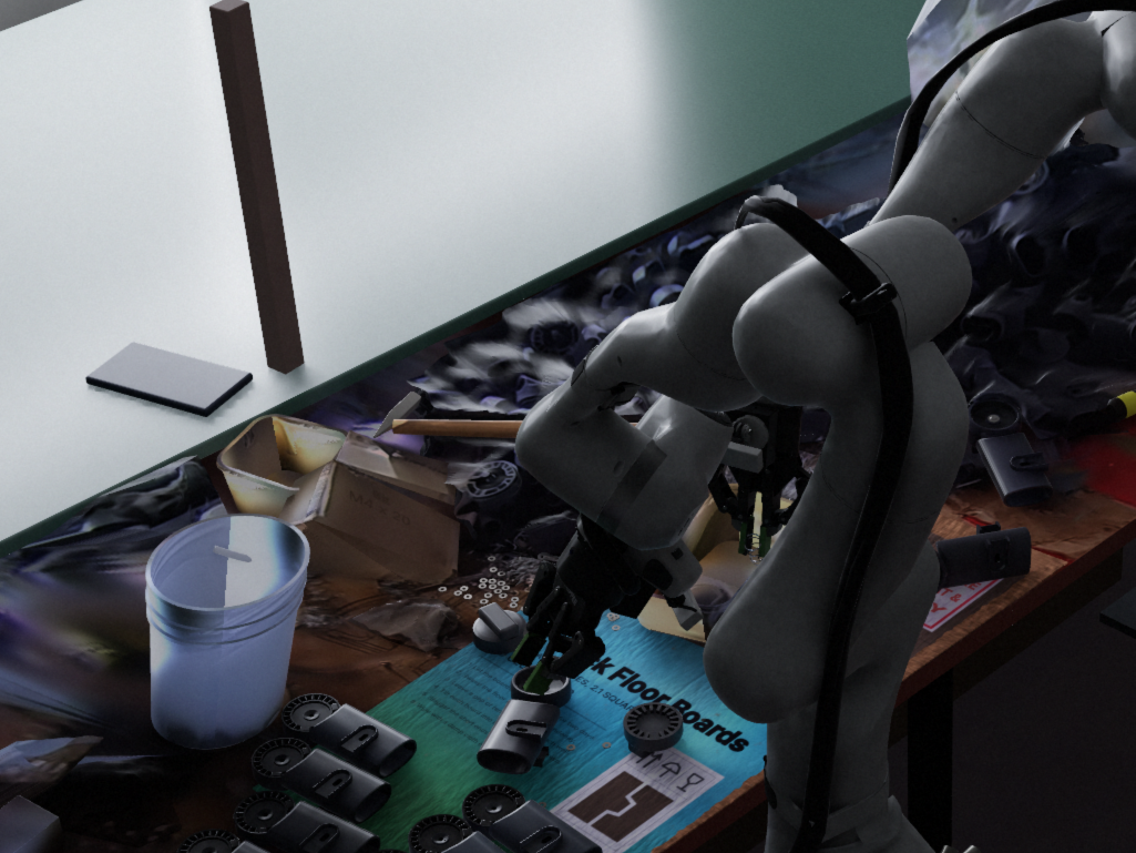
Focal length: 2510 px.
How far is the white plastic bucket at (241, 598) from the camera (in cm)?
272.6
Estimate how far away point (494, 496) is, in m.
2.925
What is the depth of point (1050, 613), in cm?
387.7
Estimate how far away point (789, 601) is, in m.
2.126
